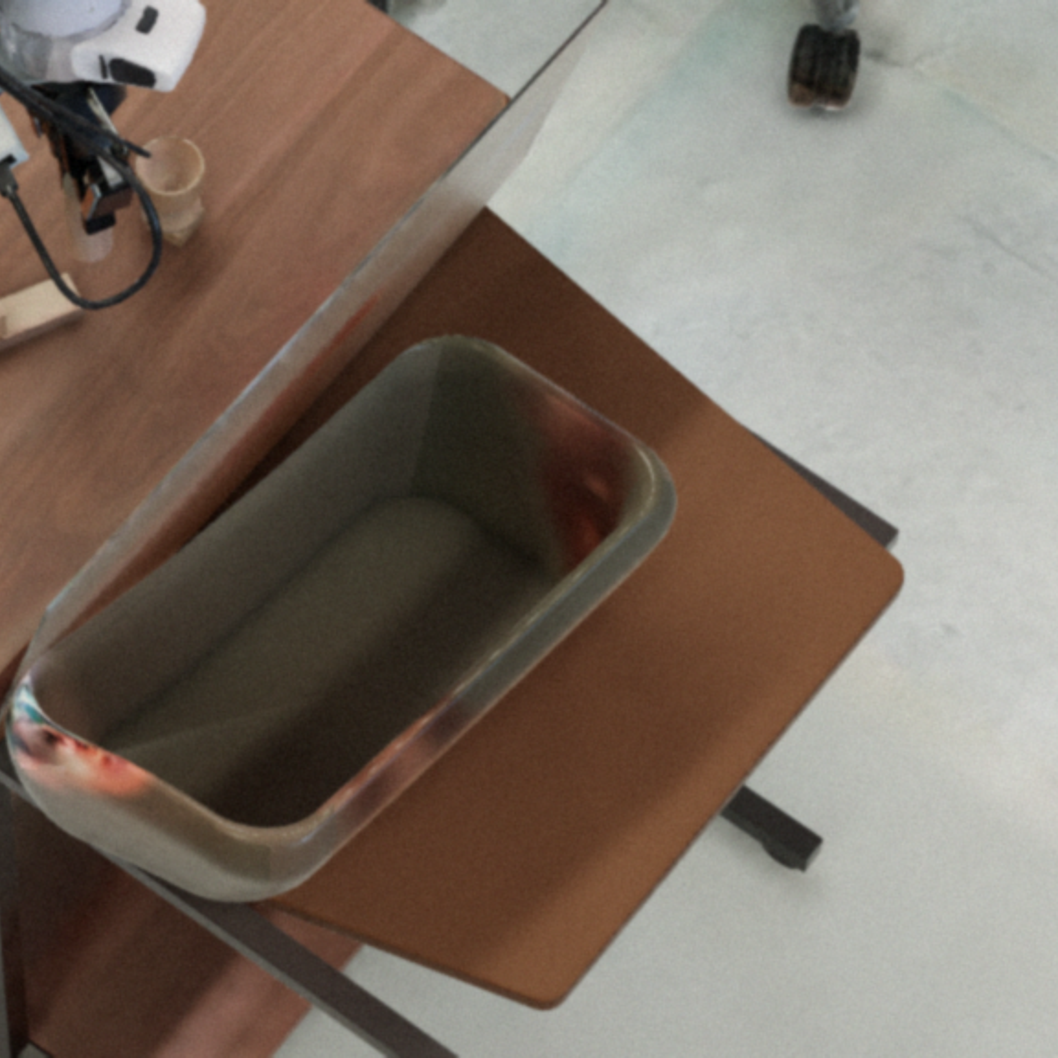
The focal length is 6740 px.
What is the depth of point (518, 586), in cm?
462.9
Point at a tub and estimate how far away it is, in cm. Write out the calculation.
Position in the image: (395, 594)
Edges: (90, 844), (578, 400)
Size in pixels = sqrt((578 - 90)**2 + (844 - 400)**2) = 660 px
Physical size ~ 44.2 cm
Distance from the camera = focal length * physical size / size in pixels = 6740 * 44.2 / 660 = 451.4 cm
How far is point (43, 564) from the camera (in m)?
4.478
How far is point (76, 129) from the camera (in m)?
4.365
